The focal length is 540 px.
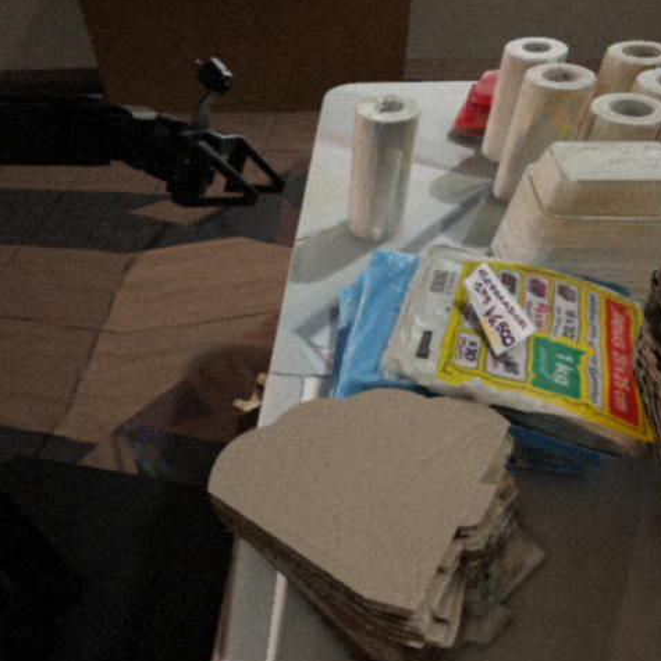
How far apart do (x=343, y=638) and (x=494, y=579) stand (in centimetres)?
15.0

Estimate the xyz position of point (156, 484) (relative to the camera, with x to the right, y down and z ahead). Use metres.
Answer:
(-0.373, 0.328, 1.103)

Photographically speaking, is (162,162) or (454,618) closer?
(454,618)

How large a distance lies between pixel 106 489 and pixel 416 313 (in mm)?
815

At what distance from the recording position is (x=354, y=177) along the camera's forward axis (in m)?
0.85

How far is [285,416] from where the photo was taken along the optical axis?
54.4 cm

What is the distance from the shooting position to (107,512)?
105.6cm

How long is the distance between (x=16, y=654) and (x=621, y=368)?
102.1 centimetres

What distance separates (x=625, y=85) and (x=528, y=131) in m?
0.17

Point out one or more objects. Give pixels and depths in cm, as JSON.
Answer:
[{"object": "blue pack", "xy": [380, 326], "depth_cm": 63.8}, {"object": "white tightly wound roll", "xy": [388, 148], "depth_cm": 79.5}]

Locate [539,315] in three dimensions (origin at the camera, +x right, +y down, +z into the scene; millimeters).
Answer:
(228, -17, 637)

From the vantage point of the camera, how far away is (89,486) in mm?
1096

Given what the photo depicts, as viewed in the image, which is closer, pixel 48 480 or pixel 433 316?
pixel 433 316

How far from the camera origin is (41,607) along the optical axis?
3.028 feet

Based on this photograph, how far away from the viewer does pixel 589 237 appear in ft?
2.26

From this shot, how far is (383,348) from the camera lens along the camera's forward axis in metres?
0.61

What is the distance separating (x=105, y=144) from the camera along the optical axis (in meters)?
0.59

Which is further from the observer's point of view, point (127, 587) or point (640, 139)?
point (127, 587)
